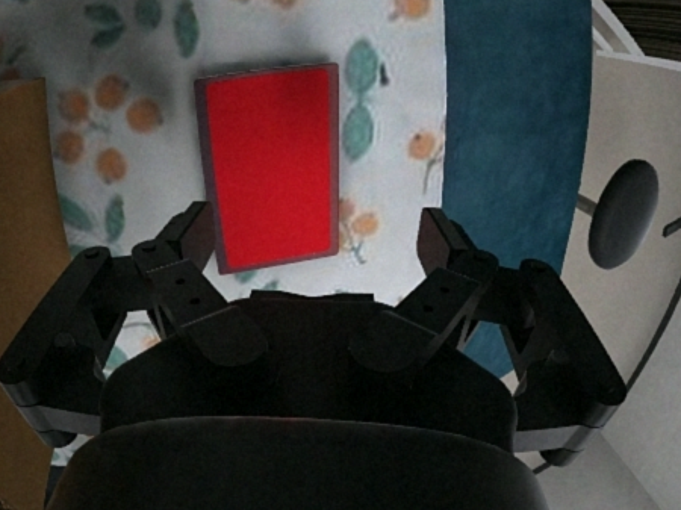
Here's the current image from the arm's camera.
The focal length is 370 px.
how far ahead along the gripper direction is the spot at <195, 61>
Use centimetres. Tell me briefly. 7.2 centimeters or so.
how far ahead along the gripper direction is the red rectangular box at <294, 127>
Use centimetres. Tell me briefly. 7.0 centimeters or so.
how far ahead along the gripper direction is the spot at <320, 117>
Use centimetres. Tell me briefly. 7.4 centimeters or so.
how far ahead along the gripper direction is the spot at <35, 91>
Use centimetres. Tell me briefly. 3.5 centimeters or so.
How should I move, left or right, to get my gripper in line with the red rectangular box at <294, 127>? Tell me briefly. My answer: left.
Checking alignment with the spot at <35, 91>: does the arm go left or right? Answer in a sentence. Pretty sure it's left.
left/right + up/down from the gripper axis to the spot at <320, 117>
Use centimetres. Answer in a sentence. 0.0 centimeters to the right and 3.1 centimeters up should do it.
